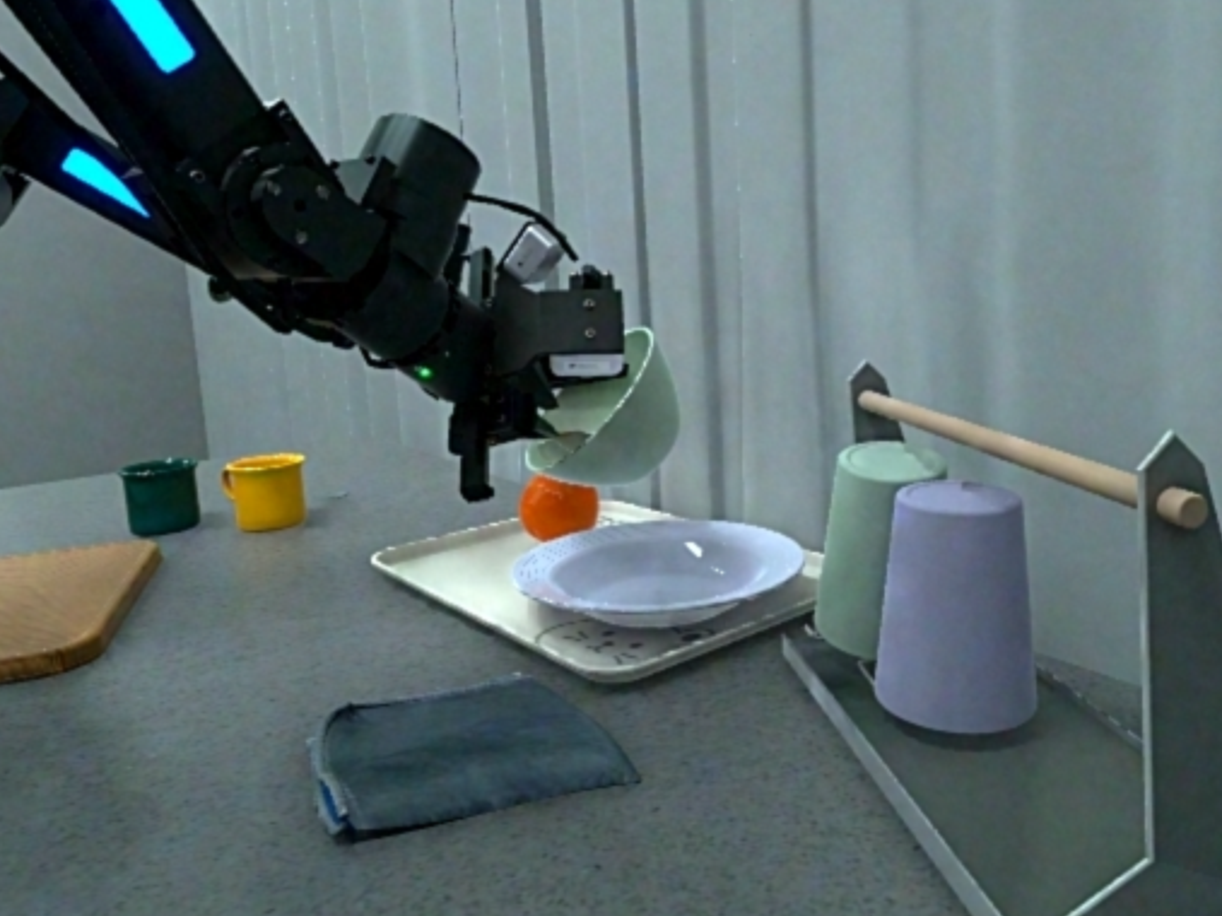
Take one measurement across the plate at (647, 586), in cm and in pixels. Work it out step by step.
Physical size ≈ 21.4 cm
Opposite edges: (510, 574), (797, 574)
Size in the image = 797 − 510 = 287 px
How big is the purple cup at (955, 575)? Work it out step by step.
Physical size ≈ 12.9 cm
Opposite edges: (955, 479), (955, 732)
Size in the image = 732 − 479 = 253 px
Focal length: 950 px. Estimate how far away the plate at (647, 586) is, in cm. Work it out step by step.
Distance = focal length × physical size ÷ size in the image = 950 × 21.4 ÷ 287 = 70.8 cm
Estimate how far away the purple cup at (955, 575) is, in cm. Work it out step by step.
Distance = focal length × physical size ÷ size in the image = 950 × 12.9 ÷ 253 = 48.4 cm
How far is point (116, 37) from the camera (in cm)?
37.1
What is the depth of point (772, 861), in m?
0.414
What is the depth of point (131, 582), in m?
0.804
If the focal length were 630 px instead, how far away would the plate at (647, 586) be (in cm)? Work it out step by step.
Distance = focal length × physical size ÷ size in the image = 630 × 21.4 ÷ 287 = 47.0 cm
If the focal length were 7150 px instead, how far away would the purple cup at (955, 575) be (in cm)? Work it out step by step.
Distance = focal length × physical size ÷ size in the image = 7150 × 12.9 ÷ 253 = 364.6 cm
